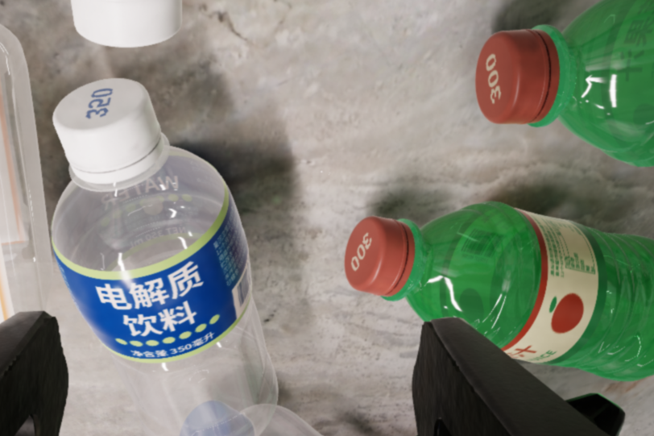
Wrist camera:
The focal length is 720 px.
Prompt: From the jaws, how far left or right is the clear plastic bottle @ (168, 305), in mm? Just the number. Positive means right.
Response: -26

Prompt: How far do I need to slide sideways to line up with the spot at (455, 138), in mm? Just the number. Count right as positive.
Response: 81

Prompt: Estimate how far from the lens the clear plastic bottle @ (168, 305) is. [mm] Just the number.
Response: 229

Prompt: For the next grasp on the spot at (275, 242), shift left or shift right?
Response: right

